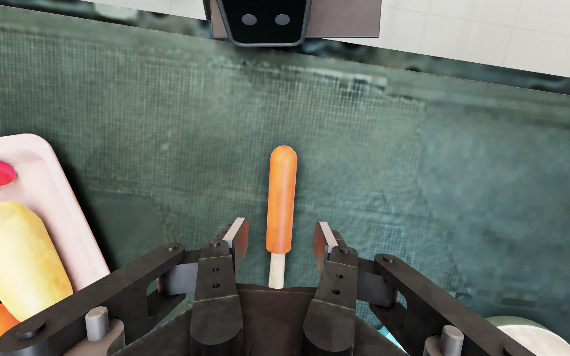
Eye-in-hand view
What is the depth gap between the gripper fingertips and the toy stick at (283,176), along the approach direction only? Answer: 1.2 centimetres
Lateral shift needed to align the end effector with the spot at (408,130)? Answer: Right 9.2 centimetres
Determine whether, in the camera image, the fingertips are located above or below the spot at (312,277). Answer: Above
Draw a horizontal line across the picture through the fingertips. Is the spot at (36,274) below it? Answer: Yes
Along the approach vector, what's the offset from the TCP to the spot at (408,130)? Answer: 3.3 centimetres
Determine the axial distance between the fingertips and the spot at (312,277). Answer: 3.3 centimetres
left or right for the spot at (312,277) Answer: Right
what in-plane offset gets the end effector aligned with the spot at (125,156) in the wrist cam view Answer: Left 11.7 centimetres, up 4.9 centimetres
